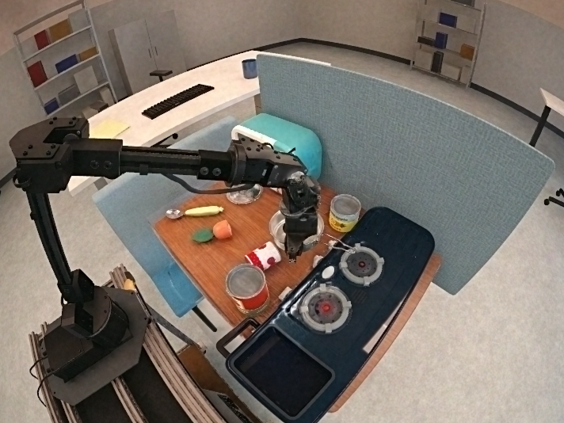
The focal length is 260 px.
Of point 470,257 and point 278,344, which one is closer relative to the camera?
point 278,344

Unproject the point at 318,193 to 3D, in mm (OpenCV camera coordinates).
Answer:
(48, -23, 336)

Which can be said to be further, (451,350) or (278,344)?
(451,350)

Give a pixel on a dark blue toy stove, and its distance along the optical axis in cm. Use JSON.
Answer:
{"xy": [347, 333], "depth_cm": 38.0}

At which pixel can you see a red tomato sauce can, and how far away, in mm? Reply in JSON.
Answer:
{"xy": [250, 291], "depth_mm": 407}

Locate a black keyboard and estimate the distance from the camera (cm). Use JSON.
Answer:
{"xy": [179, 97], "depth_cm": 109.6}

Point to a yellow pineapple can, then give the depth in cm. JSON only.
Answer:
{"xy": [344, 214], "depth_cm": 54.1}

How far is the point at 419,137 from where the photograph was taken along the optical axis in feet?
1.355

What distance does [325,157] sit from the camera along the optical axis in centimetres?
62.5

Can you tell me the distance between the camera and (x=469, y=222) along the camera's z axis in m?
0.421

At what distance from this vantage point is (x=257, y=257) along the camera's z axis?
488 millimetres

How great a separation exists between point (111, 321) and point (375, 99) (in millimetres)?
609

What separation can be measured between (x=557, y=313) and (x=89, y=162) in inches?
82.23

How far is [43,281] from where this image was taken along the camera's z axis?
4.066 ft

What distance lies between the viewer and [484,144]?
324 millimetres

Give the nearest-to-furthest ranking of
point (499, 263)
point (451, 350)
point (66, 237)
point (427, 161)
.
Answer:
1. point (427, 161)
2. point (451, 350)
3. point (499, 263)
4. point (66, 237)

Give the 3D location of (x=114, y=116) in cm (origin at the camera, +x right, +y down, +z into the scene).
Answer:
(-88.8, -50.5, 111.8)

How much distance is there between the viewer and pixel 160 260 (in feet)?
2.634

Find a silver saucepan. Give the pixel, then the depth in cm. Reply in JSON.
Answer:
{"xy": [306, 245], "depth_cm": 43.7}

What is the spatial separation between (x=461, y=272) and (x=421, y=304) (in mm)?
723

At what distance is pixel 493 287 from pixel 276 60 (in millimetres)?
1530

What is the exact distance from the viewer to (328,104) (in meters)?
0.521
